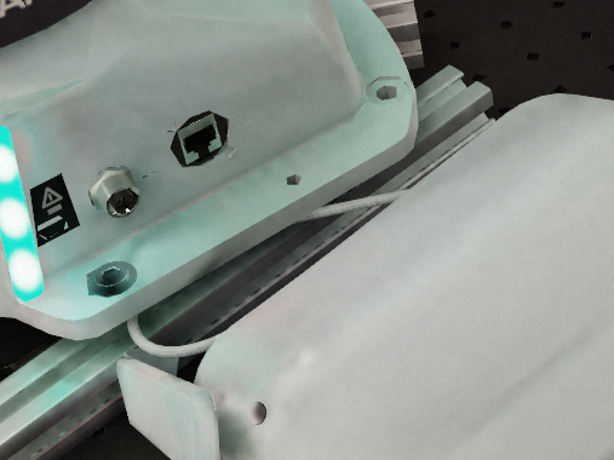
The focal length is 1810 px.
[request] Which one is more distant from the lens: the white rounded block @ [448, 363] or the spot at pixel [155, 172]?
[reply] The spot at pixel [155, 172]
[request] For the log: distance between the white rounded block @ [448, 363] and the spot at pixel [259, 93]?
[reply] 15.1 centimetres
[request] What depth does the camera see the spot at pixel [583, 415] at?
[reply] 56.6 centimetres
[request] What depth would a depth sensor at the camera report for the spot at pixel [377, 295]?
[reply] 55.4 centimetres
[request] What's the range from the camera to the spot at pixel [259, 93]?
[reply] 65.6 centimetres
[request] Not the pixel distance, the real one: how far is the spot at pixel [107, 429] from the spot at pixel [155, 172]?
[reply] 9.5 centimetres
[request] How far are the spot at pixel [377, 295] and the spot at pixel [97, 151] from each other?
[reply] 13.0 centimetres
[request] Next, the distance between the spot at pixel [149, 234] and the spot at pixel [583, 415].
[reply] 18.2 centimetres
